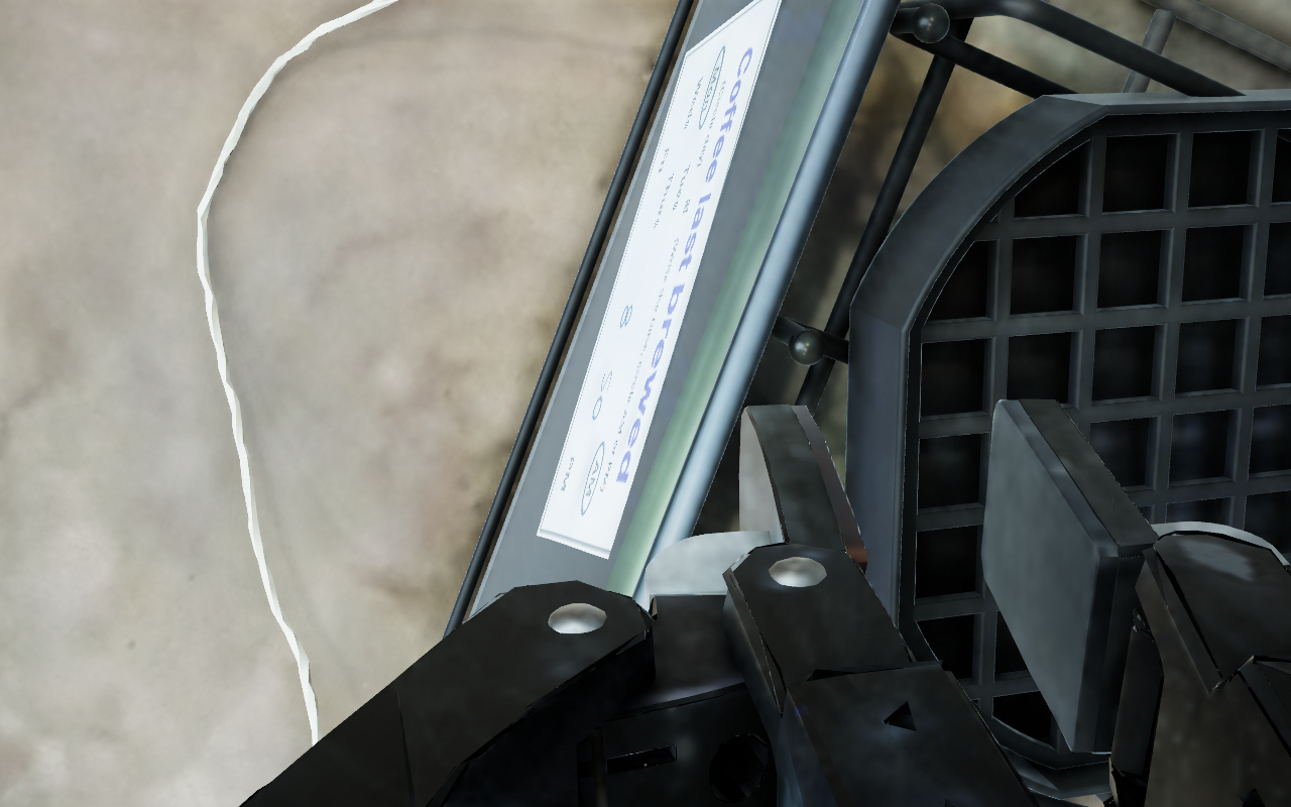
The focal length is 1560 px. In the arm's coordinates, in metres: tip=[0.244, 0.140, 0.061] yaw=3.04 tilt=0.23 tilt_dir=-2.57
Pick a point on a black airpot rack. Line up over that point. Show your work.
Black airpot rack: at (701, 279)
Going straight down, the gripper lands at: (609, 289)
Gap right in the image: about -0.003 m
Gap up in the image: about 0.014 m
Image right, in the arm's axes = (cos(yaw), sin(yaw)) = (cos(3.04), sin(3.04)) = (-0.995, 0.101)
Image up, in the arm's axes = (-sin(yaw), cos(yaw)) = (-0.101, -0.995)
Move = gap right * image right + gap up * image up = -0.003 * (-0.995, 0.101) + 0.014 * (-0.101, -0.995) = (0.002, -0.014) m
New position = tip + move = (0.244, 0.140) + (0.002, -0.014) = (0.246, 0.126) m
Distance to move = sqrt(0.002^2 + (-0.014)^2) = 0.014 m
Lined up before moving (within 0.02 m)? 0.014 < 0.02, so yes
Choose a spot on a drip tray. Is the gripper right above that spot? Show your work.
Drip tray: at (890, 316)
Going straight down, the gripper lands at: (609, 289)
Gap right in the image: about 0.017 m
Gap up in the image: about 0.012 m
Image right, in the arm's axes = (cos(yaw), sin(yaw)) = (cos(3.04), sin(3.04)) = (-0.995, 0.101)
Image up, in the arm's axes = (-sin(yaw), cos(yaw)) = (-0.101, -0.995)
Move = gap right * image right + gap up * image up = 0.017 * (-0.995, 0.101) + 0.012 * (-0.101, -0.995) = (-0.018, -0.010) m
New position = tip + move = (0.244, 0.140) + (-0.018, -0.010) = (0.226, 0.130) m
Distance to move = sqrt((-0.018)^2 + (-0.010)^2) = 0.021 m
Lined up (within 0.02 m)? 0.021 >= 0.02, so no
